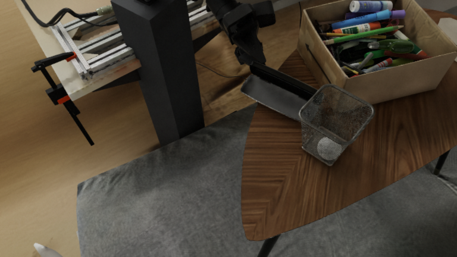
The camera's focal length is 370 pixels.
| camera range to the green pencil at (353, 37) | 29.2 inches |
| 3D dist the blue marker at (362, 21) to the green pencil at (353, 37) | 2.1 inches |
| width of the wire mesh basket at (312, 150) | 3.9 inches |
